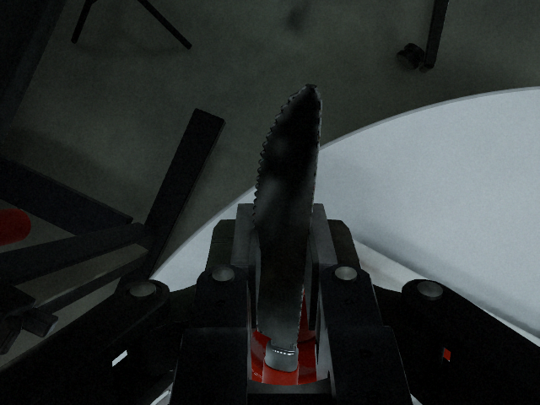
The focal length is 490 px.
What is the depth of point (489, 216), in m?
0.384
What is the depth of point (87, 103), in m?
1.132
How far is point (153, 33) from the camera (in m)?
1.122
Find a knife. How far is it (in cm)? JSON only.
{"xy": [282, 276], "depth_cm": 15.1}
